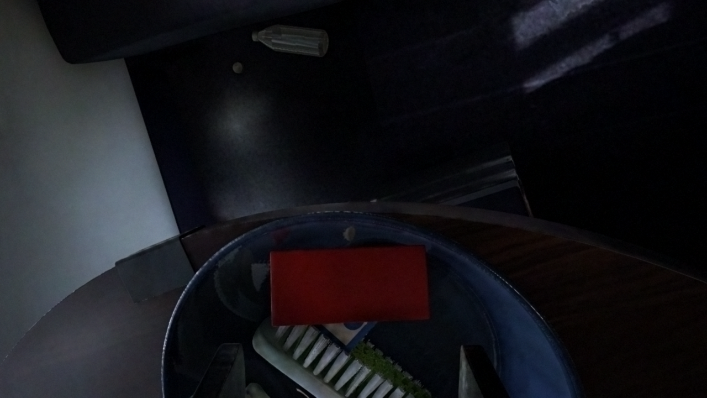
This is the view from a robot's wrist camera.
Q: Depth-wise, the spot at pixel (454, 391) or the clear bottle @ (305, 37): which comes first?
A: spot at pixel (454, 391)
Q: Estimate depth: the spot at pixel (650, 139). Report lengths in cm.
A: 116.1
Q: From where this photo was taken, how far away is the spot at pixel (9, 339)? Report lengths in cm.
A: 87.6
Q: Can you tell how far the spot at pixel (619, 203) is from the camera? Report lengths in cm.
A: 120.9
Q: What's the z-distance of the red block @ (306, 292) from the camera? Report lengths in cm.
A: 19.0
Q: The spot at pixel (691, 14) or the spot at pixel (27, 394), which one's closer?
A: spot at pixel (27, 394)
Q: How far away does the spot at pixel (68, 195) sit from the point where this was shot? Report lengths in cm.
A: 105.1
